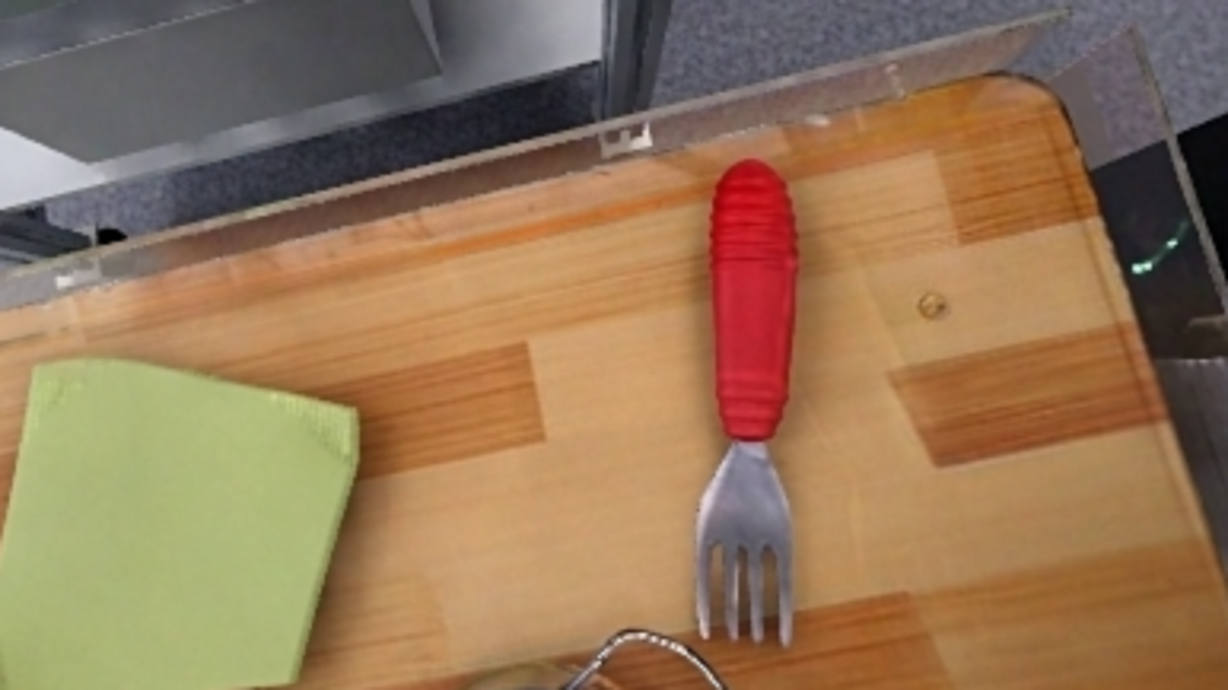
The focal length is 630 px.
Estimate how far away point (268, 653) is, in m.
0.173
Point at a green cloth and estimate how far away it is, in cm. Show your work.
Location: (167, 516)
Edge pixels: (3, 527), (321, 589)
Size in the image = √((321 − 3)² + (589 − 527)²) = 324 px
Real size ≈ 9.8 cm
Depth = focal length × real size / size in the image = 630 × 9.8 / 324 = 19.1 cm
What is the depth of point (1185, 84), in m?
0.670
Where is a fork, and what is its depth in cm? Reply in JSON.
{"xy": [755, 402], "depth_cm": 16.7}
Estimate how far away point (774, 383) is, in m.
0.167
